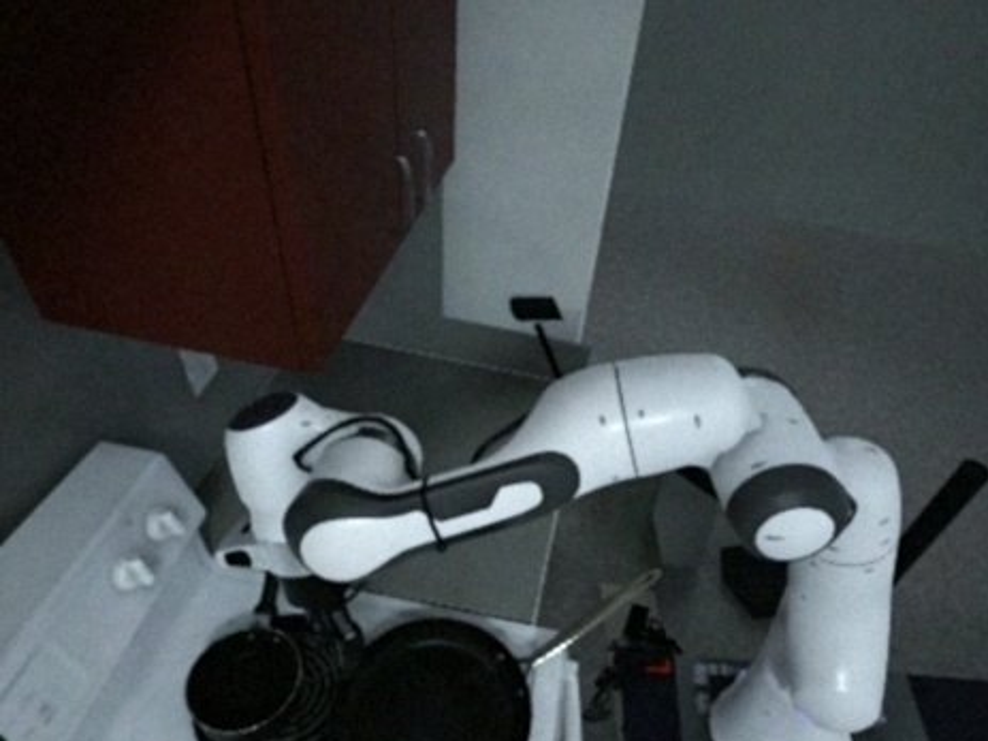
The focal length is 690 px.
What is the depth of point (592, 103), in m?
1.068
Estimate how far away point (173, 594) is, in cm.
98.9
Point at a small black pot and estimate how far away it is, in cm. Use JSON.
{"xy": [231, 701], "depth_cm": 92.4}
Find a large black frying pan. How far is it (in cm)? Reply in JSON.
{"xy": [455, 682], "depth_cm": 97.4}
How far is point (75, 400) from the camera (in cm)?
85.2
